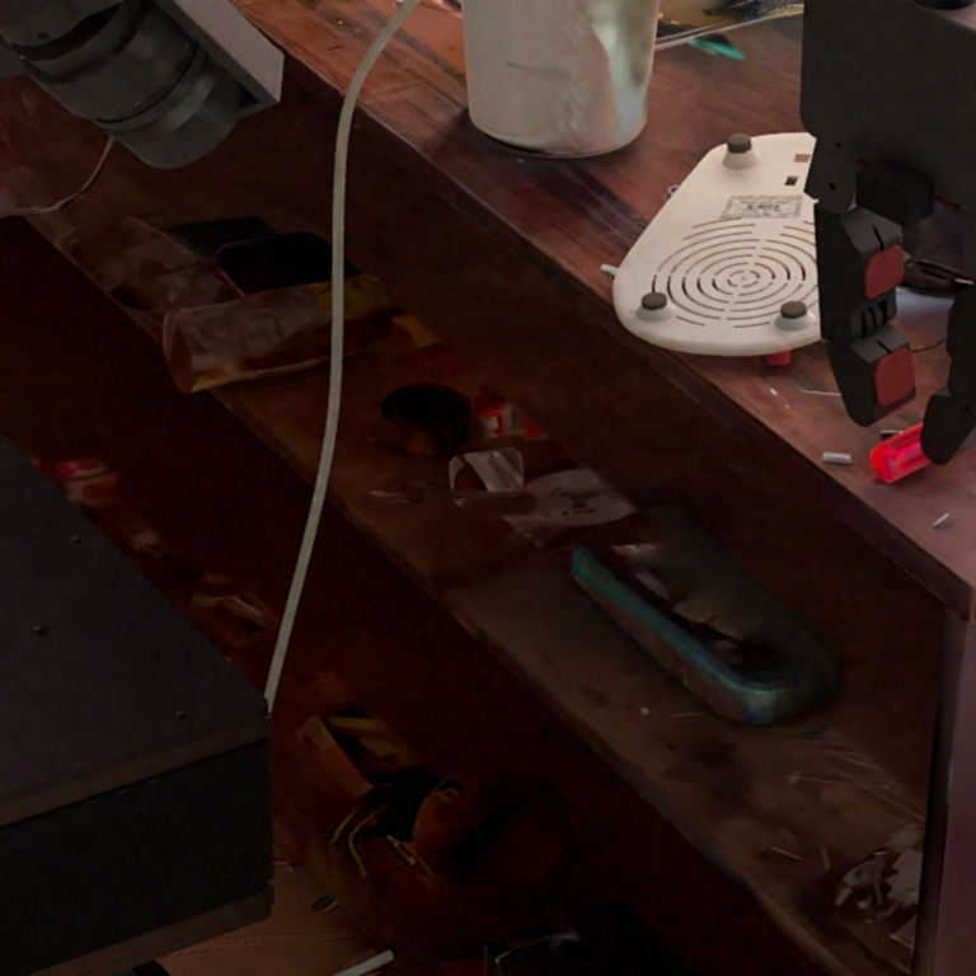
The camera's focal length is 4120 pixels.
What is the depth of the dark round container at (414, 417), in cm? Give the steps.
Actual size ≈ 7.0 cm
Edge pixels: (381, 418), (472, 418)
Size in pixels = 472 - 381 = 91 px
Distance from the camera = focal length * actual size / size in pixels = 4120 * 7.0 / 91 = 316.9 cm
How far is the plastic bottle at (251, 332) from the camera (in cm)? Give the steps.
Actual size ≈ 6.5 cm
Edge pixels: (244, 296), (260, 377)
Size in pixels = sqrt((260 - 244)^2 + (377 - 296)^2) = 83 px
Distance from the camera = focal length * actual size / size in pixels = 4120 * 6.5 / 83 = 322.7 cm
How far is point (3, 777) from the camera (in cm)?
277.3
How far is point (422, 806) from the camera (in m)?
3.240
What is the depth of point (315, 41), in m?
3.008
